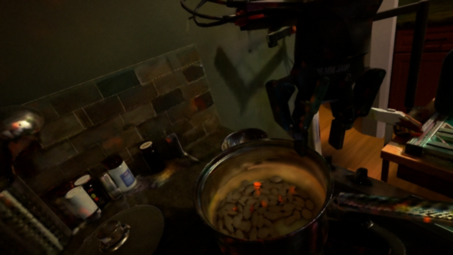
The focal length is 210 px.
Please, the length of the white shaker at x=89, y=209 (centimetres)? 9.4 centimetres
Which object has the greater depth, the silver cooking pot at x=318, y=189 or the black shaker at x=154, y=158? The black shaker
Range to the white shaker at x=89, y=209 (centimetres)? 49.6 centimetres
